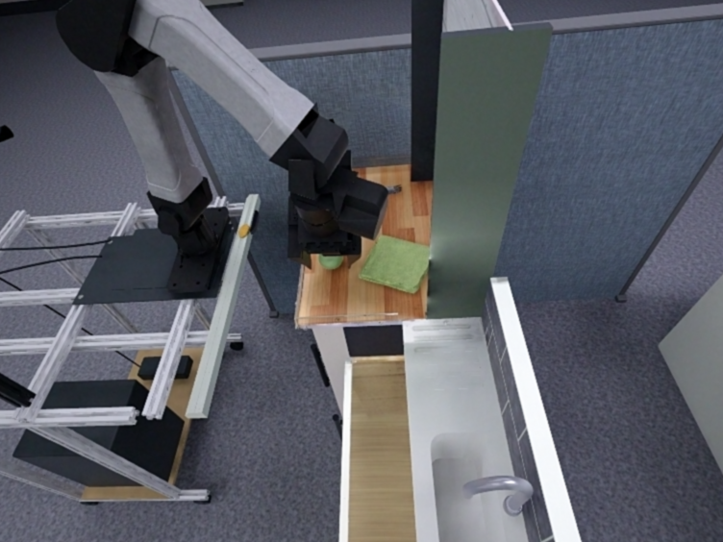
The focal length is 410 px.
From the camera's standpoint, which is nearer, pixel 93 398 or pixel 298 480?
pixel 93 398

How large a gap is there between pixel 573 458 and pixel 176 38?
119.0 centimetres

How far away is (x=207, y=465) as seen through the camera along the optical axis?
3.661 feet

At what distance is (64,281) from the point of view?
5.267ft

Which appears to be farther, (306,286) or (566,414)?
(566,414)

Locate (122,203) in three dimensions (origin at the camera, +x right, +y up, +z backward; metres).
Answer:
(-1.091, 0.309, -1.888)

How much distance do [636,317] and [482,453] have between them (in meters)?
1.012

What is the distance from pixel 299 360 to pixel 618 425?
2.953 ft

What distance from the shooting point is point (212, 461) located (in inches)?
44.13

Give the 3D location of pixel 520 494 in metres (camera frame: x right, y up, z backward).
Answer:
(0.160, -0.225, -0.417)

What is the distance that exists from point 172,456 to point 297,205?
2.785 feet

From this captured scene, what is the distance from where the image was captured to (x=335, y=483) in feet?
3.475

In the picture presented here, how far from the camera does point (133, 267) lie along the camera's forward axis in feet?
2.463

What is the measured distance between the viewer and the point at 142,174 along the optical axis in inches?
79.52

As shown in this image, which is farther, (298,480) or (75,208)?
(75,208)

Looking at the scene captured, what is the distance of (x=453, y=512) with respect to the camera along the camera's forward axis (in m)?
0.562

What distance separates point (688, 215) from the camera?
1.532m
